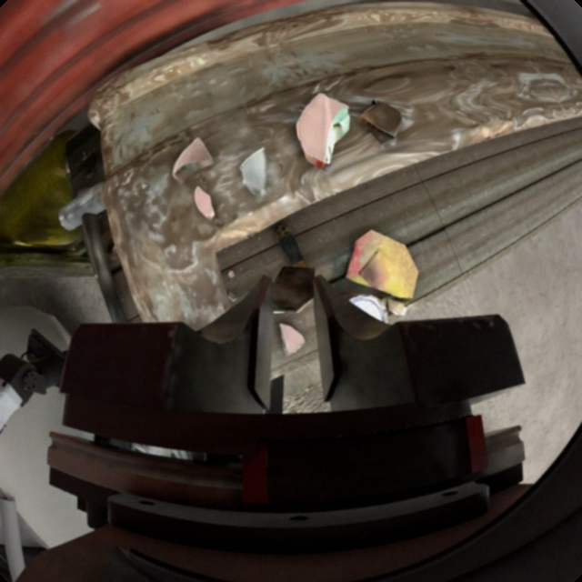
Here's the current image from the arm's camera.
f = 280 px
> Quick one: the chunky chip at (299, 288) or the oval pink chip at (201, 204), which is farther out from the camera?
The oval pink chip
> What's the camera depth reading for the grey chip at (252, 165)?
~21.6 cm
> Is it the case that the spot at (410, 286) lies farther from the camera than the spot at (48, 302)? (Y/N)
N
